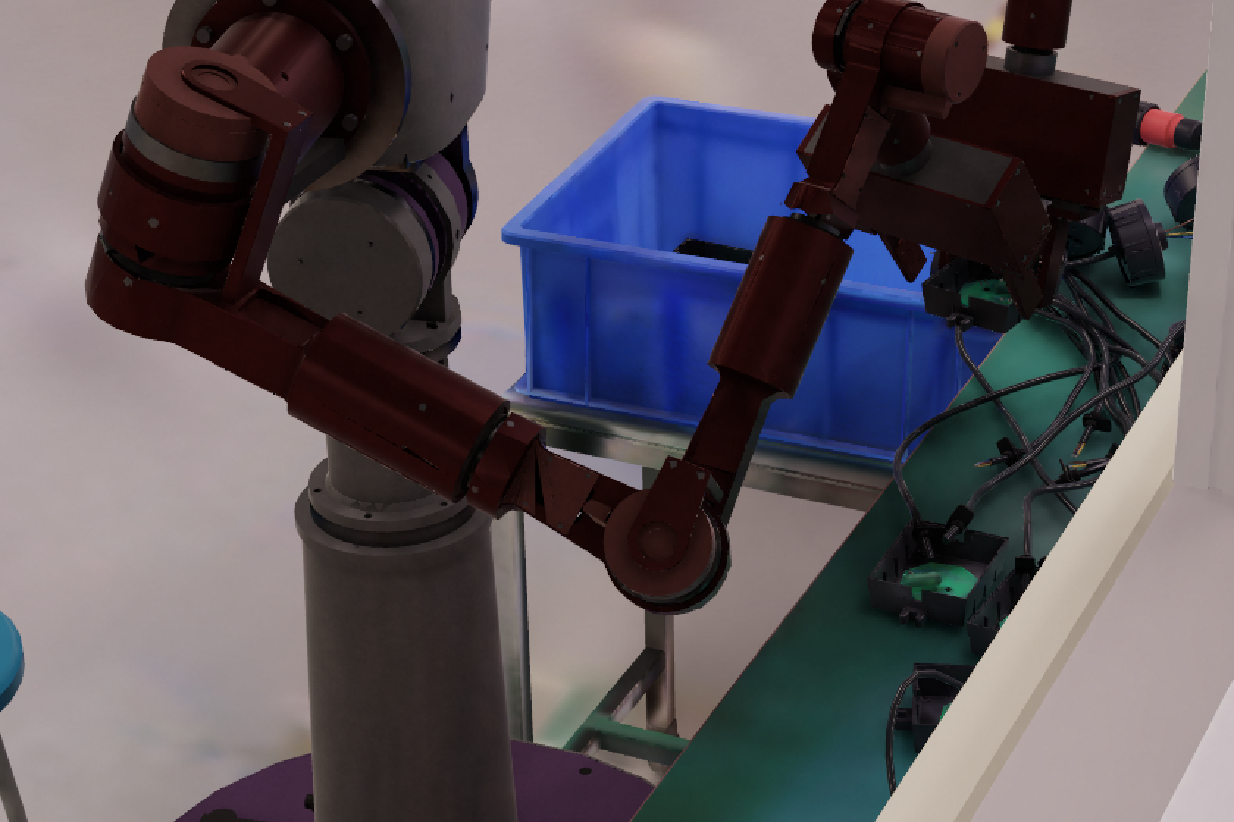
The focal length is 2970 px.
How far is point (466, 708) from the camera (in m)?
2.416
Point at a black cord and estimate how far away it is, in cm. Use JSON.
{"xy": [929, 532], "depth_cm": 211.1}
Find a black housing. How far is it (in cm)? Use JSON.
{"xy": [895, 579], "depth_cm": 210.2}
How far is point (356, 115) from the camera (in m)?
2.021
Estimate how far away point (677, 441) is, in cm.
264.9
